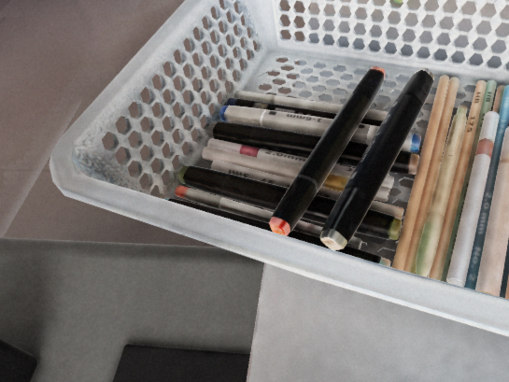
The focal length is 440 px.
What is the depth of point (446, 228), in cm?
26.3
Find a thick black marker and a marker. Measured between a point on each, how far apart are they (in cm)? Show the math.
Thick black marker: pixel (392, 134), depth ≈ 27.8 cm
Marker: pixel (506, 182), depth ≈ 26.4 cm
Gap across the image ≈ 7.1 cm
Depth gap = 27.8 − 26.4 = 1.4 cm
Distance = √(gap across the image² + depth gap²) = √(7.1² + 1.4²) = 7.2 cm
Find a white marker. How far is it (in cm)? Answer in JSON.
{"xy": [476, 194], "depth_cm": 26.5}
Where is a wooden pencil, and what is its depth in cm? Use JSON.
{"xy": [441, 90], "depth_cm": 33.6}
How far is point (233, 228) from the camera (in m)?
0.20
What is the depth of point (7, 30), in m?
1.29
